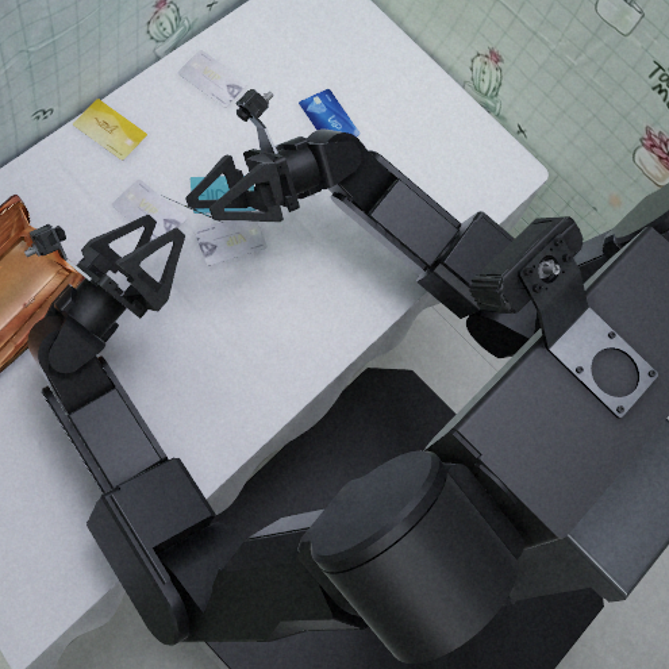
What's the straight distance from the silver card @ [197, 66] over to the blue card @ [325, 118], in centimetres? Approx. 19.4 cm
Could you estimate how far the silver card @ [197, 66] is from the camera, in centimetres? Approx. 132.7 cm
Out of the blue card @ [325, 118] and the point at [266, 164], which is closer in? The point at [266, 164]
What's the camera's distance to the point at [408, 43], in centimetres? Approx. 141.2 cm
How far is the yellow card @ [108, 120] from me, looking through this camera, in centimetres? Approx. 127.3 cm
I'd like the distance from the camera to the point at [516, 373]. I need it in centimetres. Approx. 71.4 cm
